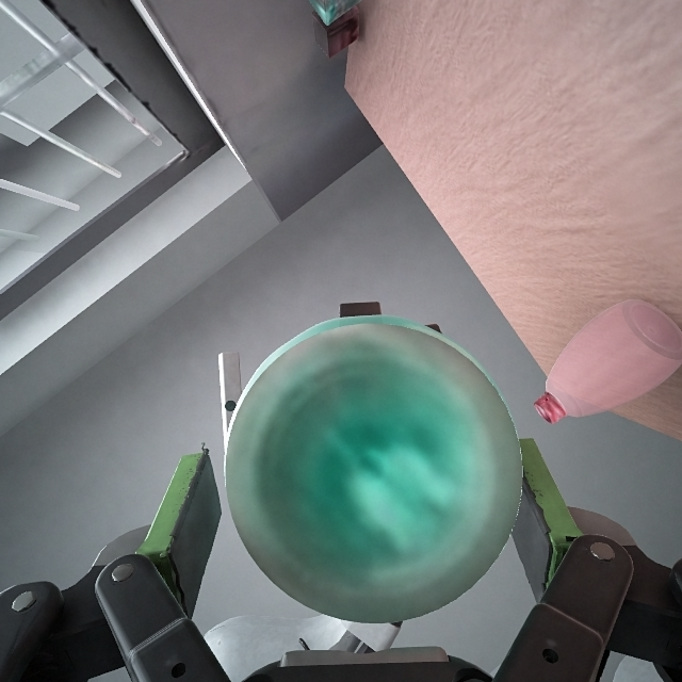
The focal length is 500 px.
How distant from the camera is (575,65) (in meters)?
0.345

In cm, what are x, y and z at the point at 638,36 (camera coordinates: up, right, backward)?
(17.7, 17.4, -29.0)

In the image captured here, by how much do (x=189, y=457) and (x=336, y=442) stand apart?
0.050m

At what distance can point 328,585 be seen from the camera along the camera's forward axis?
11.8 cm

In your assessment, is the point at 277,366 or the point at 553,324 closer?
the point at 277,366

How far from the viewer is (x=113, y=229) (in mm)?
1165

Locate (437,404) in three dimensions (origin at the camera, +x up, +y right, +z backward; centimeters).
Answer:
(-1.6, 2.4, -12.1)

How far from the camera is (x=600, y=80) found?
1.100 ft

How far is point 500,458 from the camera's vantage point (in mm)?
118

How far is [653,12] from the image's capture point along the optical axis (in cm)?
27.2

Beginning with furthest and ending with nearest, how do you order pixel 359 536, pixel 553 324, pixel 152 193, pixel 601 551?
1. pixel 152 193
2. pixel 553 324
3. pixel 359 536
4. pixel 601 551

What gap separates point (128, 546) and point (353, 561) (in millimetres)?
54

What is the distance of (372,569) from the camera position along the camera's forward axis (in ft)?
0.393

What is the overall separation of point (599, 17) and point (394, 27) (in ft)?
0.915

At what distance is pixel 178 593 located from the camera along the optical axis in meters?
0.116

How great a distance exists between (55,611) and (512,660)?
0.087 metres

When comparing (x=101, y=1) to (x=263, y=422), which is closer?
(x=263, y=422)

